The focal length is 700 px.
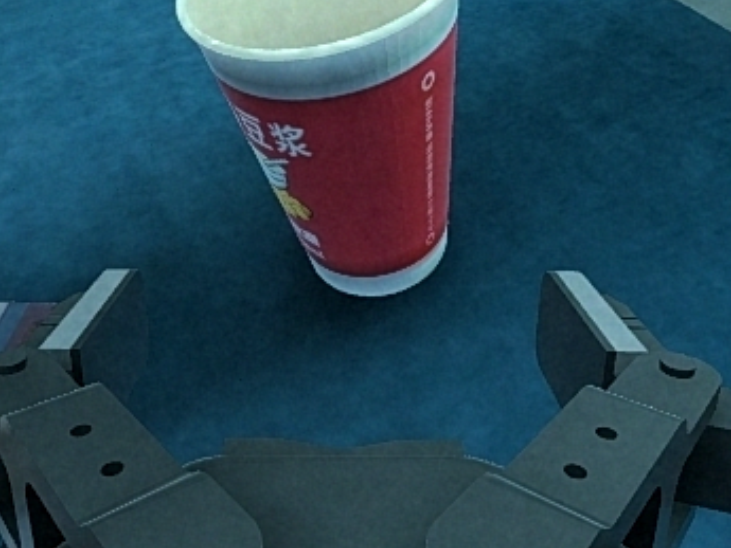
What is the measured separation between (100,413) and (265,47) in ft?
0.551

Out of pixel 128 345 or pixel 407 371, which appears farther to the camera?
pixel 407 371

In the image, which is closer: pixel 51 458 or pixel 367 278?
pixel 51 458

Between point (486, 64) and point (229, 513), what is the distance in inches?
11.68

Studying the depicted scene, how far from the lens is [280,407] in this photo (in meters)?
0.233

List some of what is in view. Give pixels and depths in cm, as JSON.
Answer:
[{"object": "red paper cup", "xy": [376, 45], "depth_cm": 16.1}]

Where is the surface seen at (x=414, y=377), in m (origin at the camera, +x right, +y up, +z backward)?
(0.016, -0.033, -0.232)

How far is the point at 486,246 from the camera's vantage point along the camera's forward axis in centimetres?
26.1

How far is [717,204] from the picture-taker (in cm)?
25.7

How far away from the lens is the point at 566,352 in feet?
0.444

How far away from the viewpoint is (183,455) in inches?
8.97

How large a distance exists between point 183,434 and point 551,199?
0.160 metres

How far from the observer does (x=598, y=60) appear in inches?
12.47

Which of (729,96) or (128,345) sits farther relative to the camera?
(729,96)

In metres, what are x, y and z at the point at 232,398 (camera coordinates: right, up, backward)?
(-0.045, -0.042, -0.238)

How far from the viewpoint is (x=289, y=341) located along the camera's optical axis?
0.248 metres

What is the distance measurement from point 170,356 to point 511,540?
0.205 metres

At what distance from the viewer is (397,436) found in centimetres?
22.1
